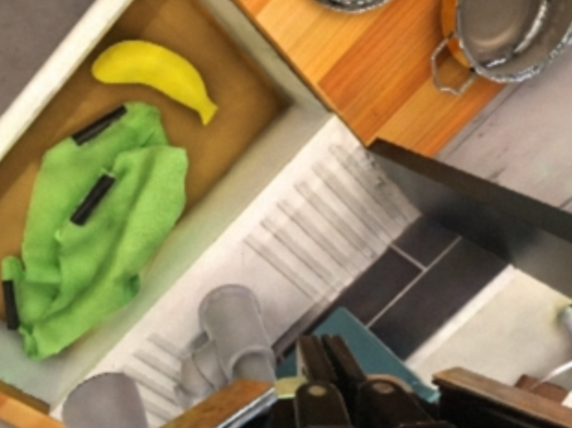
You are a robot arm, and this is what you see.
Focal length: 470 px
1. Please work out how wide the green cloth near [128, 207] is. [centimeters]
The green cloth near [128, 207] is roughly 10.9 centimeters across.
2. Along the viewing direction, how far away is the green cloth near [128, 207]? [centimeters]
The green cloth near [128, 207] is at a depth of 38.1 centimeters.
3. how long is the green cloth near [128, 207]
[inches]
The maximum extent of the green cloth near [128, 207] is roughly 9.6 inches.
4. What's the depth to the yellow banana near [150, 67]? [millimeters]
From where the picture was taken, the yellow banana near [150, 67] is about 345 millimeters away.
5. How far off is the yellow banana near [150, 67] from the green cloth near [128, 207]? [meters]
Taking depth into account, the green cloth near [128, 207] and the yellow banana near [150, 67] are 0.110 meters apart.
